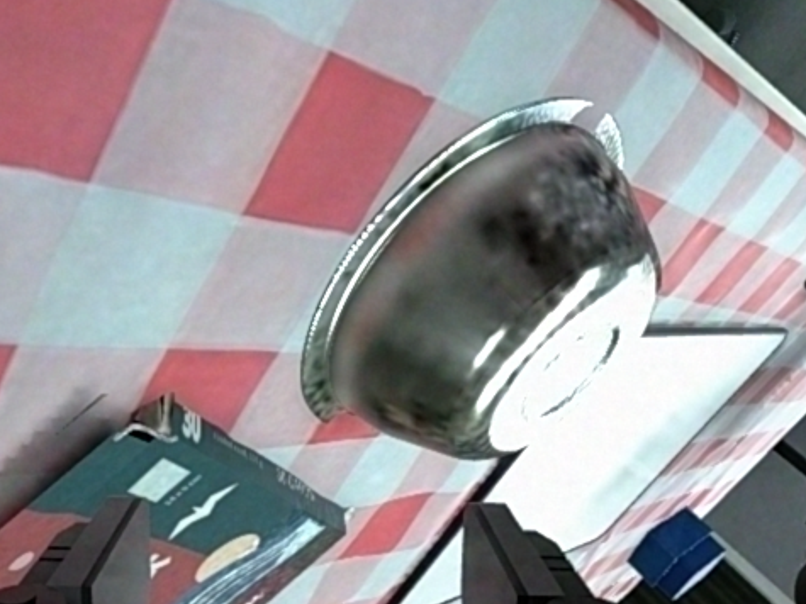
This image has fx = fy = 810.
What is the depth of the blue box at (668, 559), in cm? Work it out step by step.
True span ≈ 8.7 cm
Edges: (647, 581), (705, 523)
Span in pixels = √((705 - 647)² + (581 - 523)²) = 82 px
Depth = focal length × true span / span in pixels = 810 × 8.7 / 82 = 85.9 cm
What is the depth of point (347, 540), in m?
0.36
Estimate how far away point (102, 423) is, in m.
0.21
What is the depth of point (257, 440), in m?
0.26
